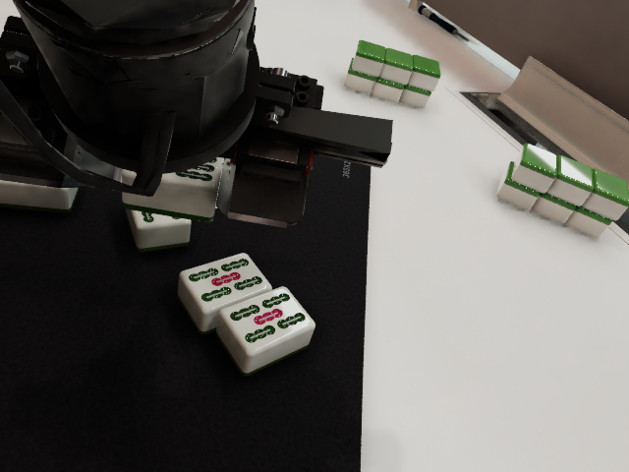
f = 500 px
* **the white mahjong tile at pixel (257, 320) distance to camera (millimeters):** 267
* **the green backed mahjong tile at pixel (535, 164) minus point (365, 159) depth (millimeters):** 252
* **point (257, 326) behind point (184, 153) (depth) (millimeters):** 114
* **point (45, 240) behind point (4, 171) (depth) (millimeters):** 128
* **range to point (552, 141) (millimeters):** 629
